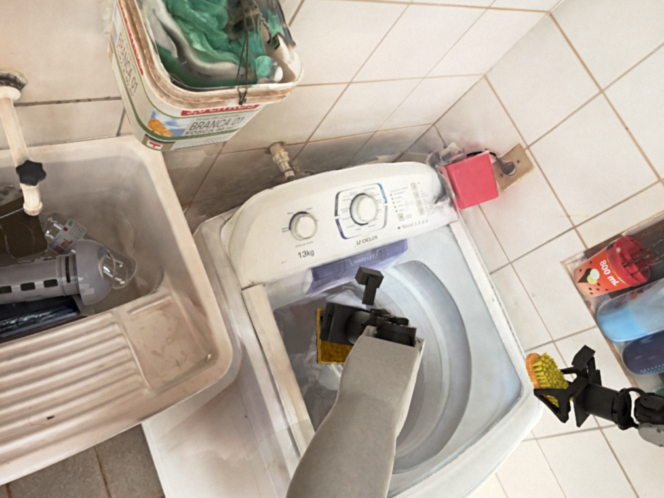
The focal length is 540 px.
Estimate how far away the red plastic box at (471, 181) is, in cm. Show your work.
True span ≈ 11.4 cm
Edge pixels: (464, 159), (479, 203)
Apparent span = √((479 - 464)² + (203 - 159)²) = 46 px
Depth = focal length × true span / apparent span = 540 × 11.4 / 46 = 133.8 cm
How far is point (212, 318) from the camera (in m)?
0.857
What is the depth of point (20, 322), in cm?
82.6
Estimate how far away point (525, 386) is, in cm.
127.0
